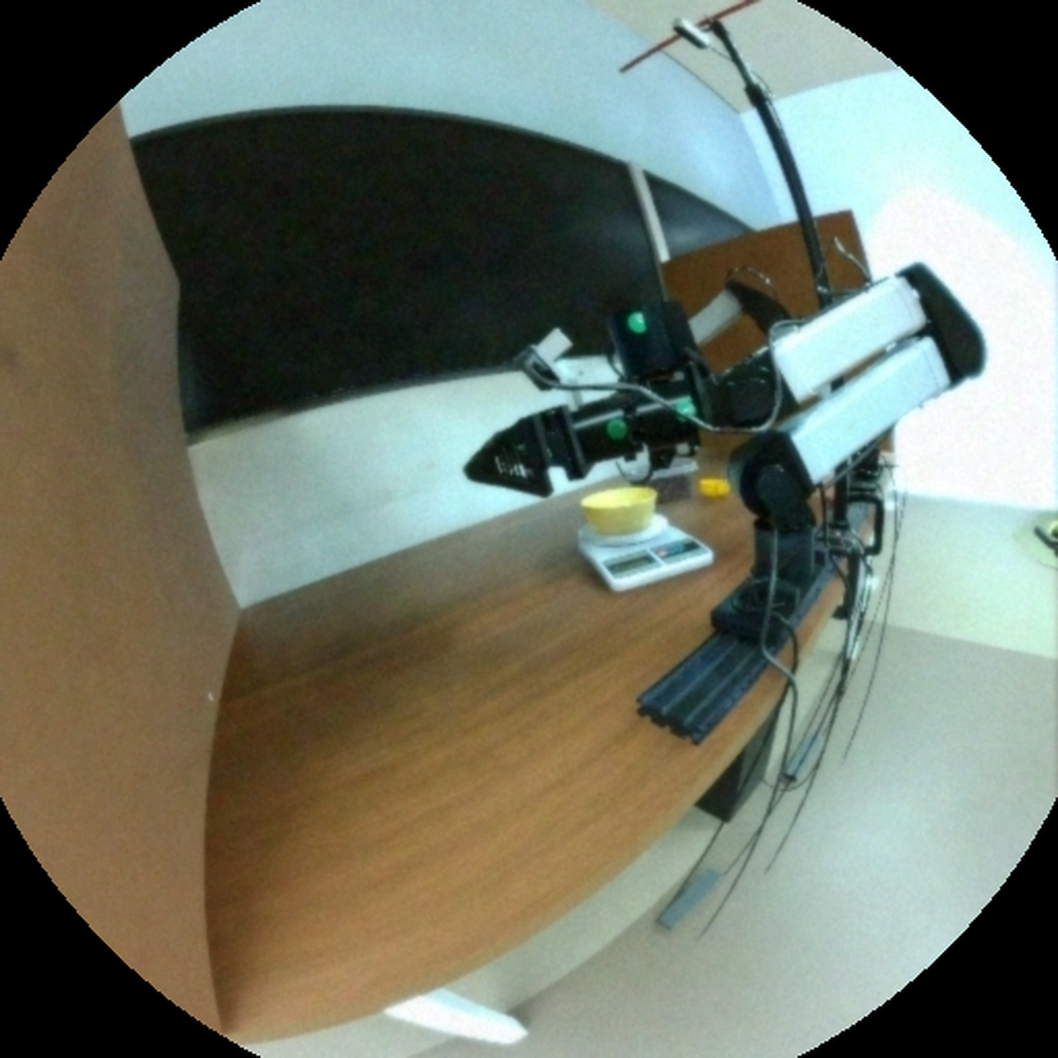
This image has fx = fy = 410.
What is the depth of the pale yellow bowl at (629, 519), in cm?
61.5
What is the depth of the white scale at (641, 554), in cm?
59.4
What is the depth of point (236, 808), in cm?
22.1
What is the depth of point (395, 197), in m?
0.802
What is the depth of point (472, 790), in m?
0.246
